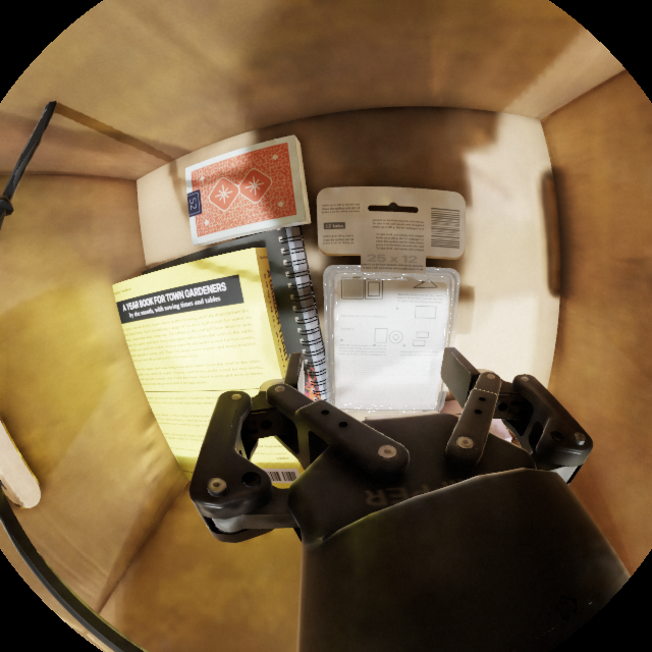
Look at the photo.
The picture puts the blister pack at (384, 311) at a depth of 7 inches.
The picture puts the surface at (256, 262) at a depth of 7 inches.
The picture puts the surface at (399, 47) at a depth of 3 inches.
